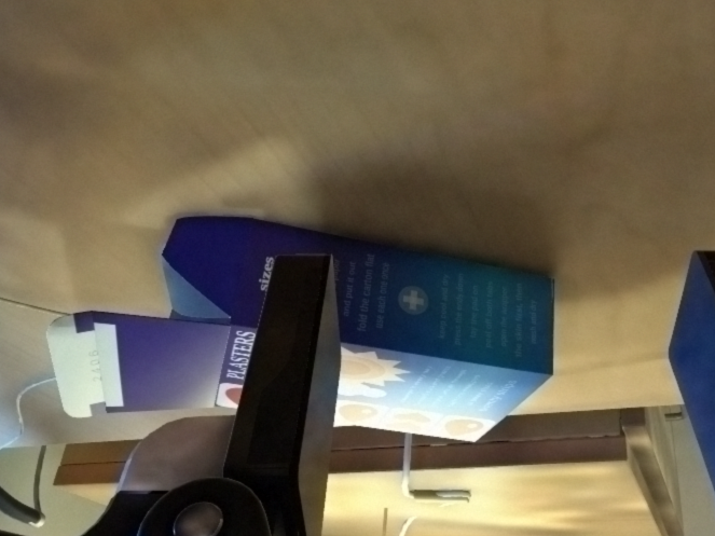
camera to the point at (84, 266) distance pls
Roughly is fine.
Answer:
The camera is 11 inches from the point at (84, 266).
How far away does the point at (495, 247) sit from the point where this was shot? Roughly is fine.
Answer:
Approximately 9 inches.
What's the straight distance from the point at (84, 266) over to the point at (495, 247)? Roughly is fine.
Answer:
Just about 6 inches.
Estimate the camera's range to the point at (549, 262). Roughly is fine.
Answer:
Looks like 9 inches.
